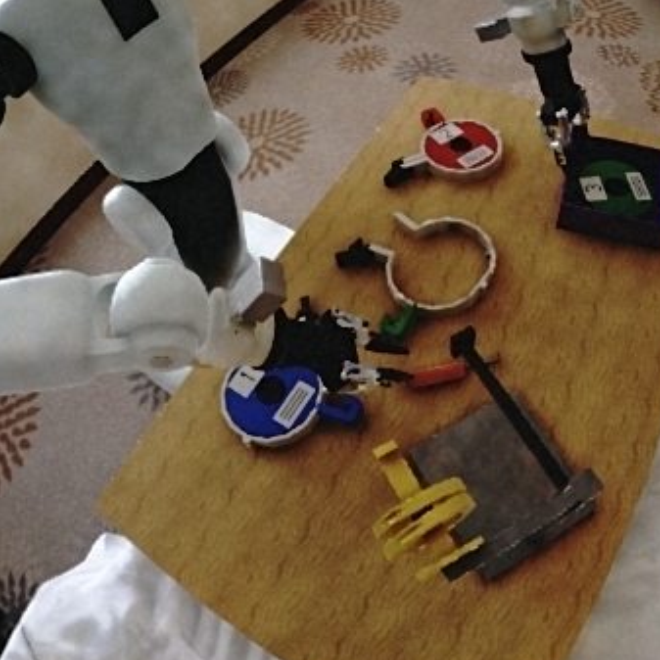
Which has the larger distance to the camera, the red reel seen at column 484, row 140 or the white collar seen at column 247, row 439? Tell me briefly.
The red reel, I'd say.
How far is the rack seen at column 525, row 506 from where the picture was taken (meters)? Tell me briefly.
0.533 metres from the camera.
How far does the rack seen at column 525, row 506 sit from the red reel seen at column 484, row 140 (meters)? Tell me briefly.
Around 0.591 metres.
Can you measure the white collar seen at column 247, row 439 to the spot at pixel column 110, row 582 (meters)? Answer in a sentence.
It's about 0.323 metres.
